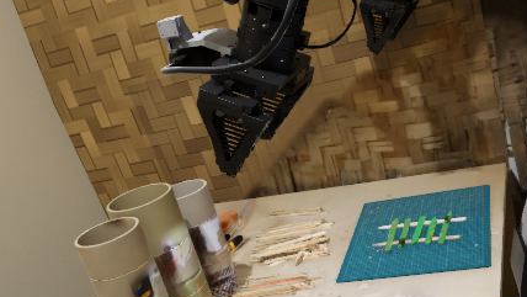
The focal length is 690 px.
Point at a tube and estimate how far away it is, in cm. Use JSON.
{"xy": [129, 274], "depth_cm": 85.8}
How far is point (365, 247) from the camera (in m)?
1.112
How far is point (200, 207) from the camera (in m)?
1.021
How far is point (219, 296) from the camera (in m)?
1.079
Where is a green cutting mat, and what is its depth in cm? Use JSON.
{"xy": [362, 269], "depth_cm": 104.5}
